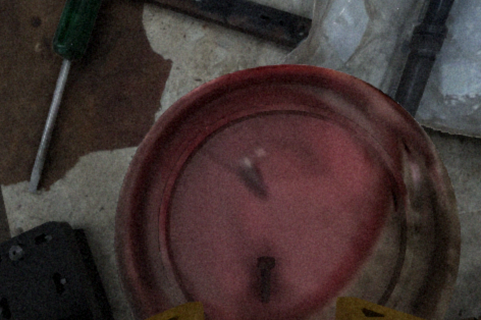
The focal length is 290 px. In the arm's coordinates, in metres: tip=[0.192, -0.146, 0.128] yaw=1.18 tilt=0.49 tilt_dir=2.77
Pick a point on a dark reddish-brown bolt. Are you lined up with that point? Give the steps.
Dark reddish-brown bolt: pixel (265, 296)
Where the gripper would land: (268, 276)
Gap right in the image ≈ -0.001 m
Gap up in the image ≈ -0.008 m
Image right, in the arm's axes = (cos(yaw), sin(yaw)) = (cos(1.18), sin(1.18)) = (0.381, 0.925)
Image up, in the arm's axes = (-sin(yaw), cos(yaw)) = (-0.925, 0.381)
Move = gap right × image right + gap up × image up = -0.001 × (0.381, 0.925) + (-0.008) × (-0.925, 0.381) = (0.007, -0.004) m
Target = tip + move = (0.192, -0.146) + (0.007, -0.004) = (0.199, -0.150) m
Distance to move = √(0.007² + (-0.004)²) = 0.008 m
Lined up (within 0.02 m)? 0.008 < 0.02, so yes
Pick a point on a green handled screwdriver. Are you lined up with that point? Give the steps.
Green handled screwdriver: pixel (79, 13)
Where the gripper would land: (268, 276)
Gap right in the image ≈ -0.154 m
Gap up in the image ≈ 0.200 m
Image right, in the arm's axes = (cos(yaw), sin(yaw)) = (cos(1.18), sin(1.18)) = (0.381, 0.925)
Image up, in the arm's axes = (-sin(yaw), cos(yaw)) = (-0.925, 0.381)
Move = gap right × image right + gap up × image up = -0.154 × (0.381, 0.925) + 0.200 × (-0.925, 0.381) = (-0.244, -0.066) m
Target = tip + move = (0.192, -0.146) + (-0.244, -0.066) = (-0.052, -0.212) m
Distance to move = √((-0.244)² + (-0.066)²) = 0.253 m
Lined up (within 0.02 m)? 0.253 ≥ 0.02, so no
